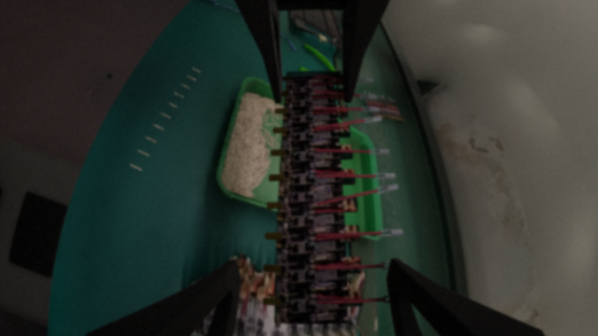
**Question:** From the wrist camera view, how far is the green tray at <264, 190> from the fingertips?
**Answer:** 6.1 inches, roughly.

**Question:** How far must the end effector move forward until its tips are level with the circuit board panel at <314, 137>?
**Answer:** The circuit board panel at <314, 137>: 2.4 inches.

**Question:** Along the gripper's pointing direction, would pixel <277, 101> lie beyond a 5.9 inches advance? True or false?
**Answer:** false

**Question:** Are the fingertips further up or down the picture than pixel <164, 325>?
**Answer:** The fingertips are further up in the picture.

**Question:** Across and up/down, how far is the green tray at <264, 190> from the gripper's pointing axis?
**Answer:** It's 1.9 inches to the left and 1.1 inches down.

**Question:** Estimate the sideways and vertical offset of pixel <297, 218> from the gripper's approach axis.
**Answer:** The in-plane displacement from the gripper axis to pixel <297, 218> amounts to 0.3 inches to the left and 0.6 inches up.

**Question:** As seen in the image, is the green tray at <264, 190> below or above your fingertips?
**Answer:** The green tray at <264, 190> appears above the fingertips in the image.

